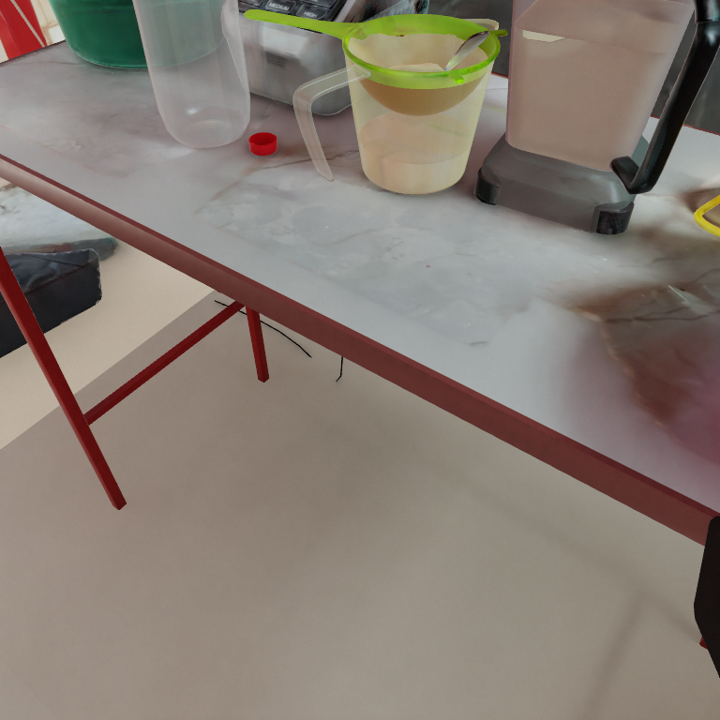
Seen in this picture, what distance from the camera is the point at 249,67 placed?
78.7cm

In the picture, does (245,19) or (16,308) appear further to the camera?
(16,308)

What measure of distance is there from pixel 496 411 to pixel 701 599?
389mm

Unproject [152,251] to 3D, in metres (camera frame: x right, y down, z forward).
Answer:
(-0.201, -0.105, 0.628)

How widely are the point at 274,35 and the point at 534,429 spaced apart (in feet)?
1.788

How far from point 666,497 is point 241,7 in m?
0.682

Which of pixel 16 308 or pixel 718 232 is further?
pixel 16 308

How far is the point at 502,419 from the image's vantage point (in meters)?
0.464

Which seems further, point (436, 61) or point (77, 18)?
point (77, 18)

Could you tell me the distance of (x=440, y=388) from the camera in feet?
1.592

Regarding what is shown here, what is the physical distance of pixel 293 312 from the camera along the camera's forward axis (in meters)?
0.543

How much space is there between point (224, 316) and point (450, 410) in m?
1.071

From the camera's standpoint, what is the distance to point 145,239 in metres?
0.621

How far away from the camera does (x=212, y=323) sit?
1.466 meters

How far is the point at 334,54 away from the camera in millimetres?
713

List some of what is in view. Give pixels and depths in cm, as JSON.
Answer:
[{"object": "metal spoon", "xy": [475, 38], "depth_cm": 49.1}, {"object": "clear plastic pitcher", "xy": [408, 122], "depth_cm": 58.4}, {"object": "green strainer", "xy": [427, 37], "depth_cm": 65.0}, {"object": "black lidded blender jar", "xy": [606, 101], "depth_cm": 53.7}, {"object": "red bottle cap", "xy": [262, 141], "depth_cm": 72.7}]

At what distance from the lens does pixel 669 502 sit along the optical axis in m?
0.413

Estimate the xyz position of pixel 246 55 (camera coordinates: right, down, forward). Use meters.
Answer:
(-0.136, -0.364, 0.777)
